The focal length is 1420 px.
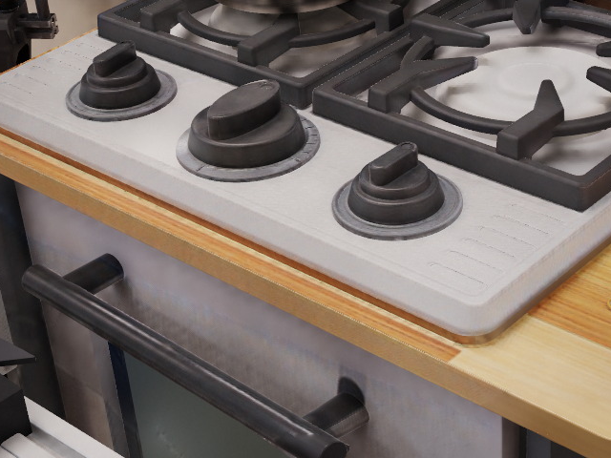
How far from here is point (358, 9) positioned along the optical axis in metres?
0.65

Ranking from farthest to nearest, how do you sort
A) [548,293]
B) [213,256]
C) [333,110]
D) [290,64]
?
1. [290,64]
2. [333,110]
3. [213,256]
4. [548,293]

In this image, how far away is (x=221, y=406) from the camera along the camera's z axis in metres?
0.55

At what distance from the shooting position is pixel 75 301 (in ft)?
2.03

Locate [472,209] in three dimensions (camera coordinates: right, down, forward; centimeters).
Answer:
(6.2, -0.7, 52.9)

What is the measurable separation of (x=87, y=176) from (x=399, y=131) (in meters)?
0.13

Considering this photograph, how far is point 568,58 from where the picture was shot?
0.61 metres

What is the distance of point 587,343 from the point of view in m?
0.48

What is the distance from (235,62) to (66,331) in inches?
7.34

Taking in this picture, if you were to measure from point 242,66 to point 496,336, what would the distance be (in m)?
0.20

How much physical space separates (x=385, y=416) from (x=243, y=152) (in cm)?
11.7

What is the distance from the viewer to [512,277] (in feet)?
1.61

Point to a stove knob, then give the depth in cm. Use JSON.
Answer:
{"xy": [250, 113], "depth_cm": 56.3}

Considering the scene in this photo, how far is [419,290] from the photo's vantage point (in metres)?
0.49

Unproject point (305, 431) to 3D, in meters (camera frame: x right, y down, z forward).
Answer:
(0.000, 0.074, 0.518)

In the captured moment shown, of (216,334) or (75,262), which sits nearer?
(216,334)

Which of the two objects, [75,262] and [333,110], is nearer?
[333,110]

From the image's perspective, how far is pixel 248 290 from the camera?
0.53 meters
